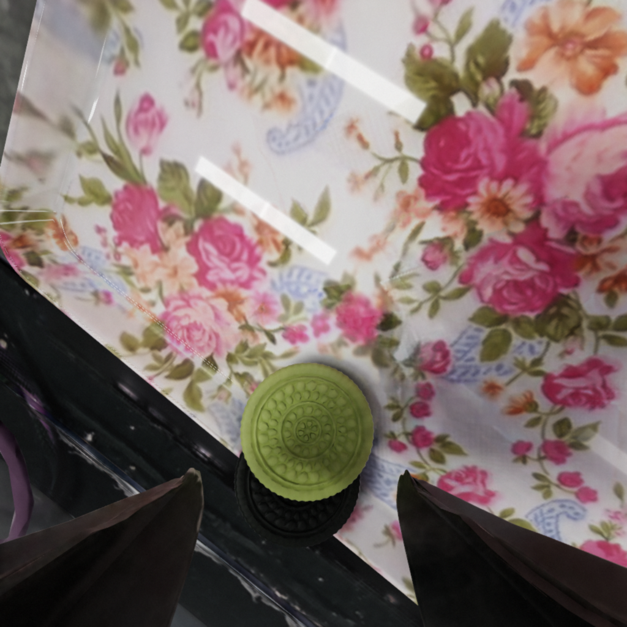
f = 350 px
[request] How much distance separates the camera from the green cookie located at (327, 437)? Say it as you would aloud.
[reply] One hundred eighteen millimetres
[request] Measure how far the point at (160, 286) and the green cookie located at (327, 437) are from each other. Say it as you would aloud.
[reply] Ninety millimetres
[request] What distance is the point at (367, 519) from the camera at? Say it as you would aloud.
[reply] One hundred thirty-eight millimetres
[request] If I'm looking through this camera, how far away is the point at (78, 310)? Say it as you would aloud.
[reply] One hundred forty-one millimetres
[request] Figure out whether the point at (160, 286) or the point at (518, 139) is nearer the camera.
[reply] The point at (518, 139)
[request] Of the two, the point at (251, 578) and the point at (206, 7), which one is farther back?
[reply] The point at (251, 578)
[request] please estimate depth for the point at (185, 462)
Say it as you would aloud.
[reply] One hundred sixty-nine millimetres
